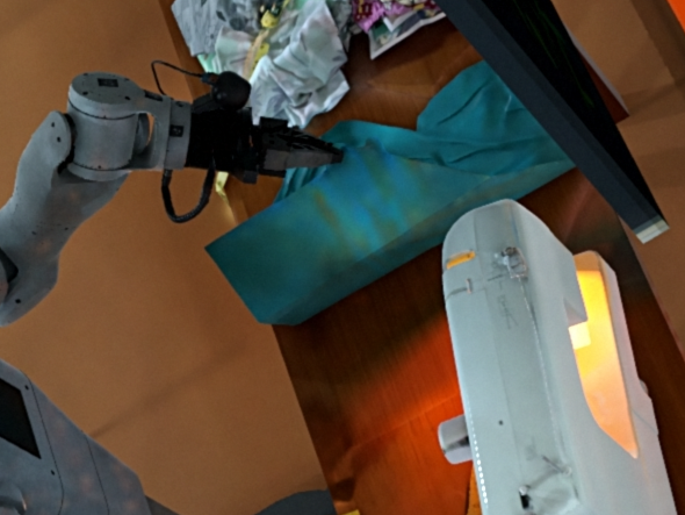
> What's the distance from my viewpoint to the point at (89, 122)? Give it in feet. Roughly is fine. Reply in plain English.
I'd estimate 7 feet.
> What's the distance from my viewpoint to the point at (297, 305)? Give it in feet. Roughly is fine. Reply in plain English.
I'd estimate 8 feet.
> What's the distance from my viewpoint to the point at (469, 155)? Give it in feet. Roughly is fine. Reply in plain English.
I'd estimate 8 feet.
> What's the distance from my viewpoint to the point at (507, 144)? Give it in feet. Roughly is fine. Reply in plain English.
I'd estimate 8 feet.
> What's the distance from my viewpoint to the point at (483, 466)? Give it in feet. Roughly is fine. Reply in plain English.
I'd estimate 7 feet.
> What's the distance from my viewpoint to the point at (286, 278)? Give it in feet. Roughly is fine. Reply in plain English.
I'd estimate 8 feet.
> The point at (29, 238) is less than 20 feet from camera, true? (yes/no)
Yes.
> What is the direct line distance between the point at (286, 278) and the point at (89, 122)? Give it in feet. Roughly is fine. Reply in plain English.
1 foot or so.
